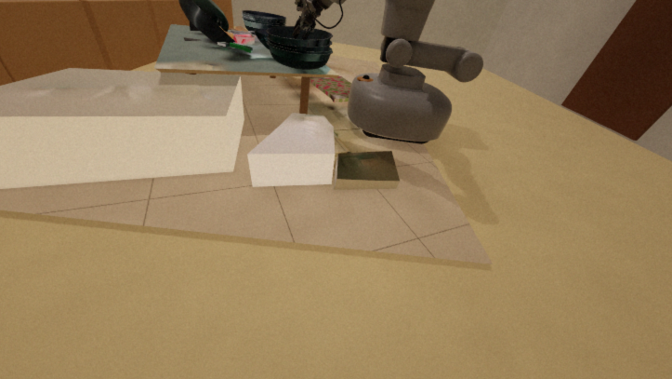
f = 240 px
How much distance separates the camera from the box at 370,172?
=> 1.018 meters
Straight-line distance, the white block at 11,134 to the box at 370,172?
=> 1.105 meters
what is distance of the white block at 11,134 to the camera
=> 0.659 meters
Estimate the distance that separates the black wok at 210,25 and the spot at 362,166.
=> 1.126 meters
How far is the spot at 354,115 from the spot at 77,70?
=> 1.195 meters
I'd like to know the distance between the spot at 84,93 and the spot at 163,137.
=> 0.311 meters
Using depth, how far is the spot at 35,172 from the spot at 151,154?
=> 0.316 meters
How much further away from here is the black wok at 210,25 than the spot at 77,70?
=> 0.332 meters
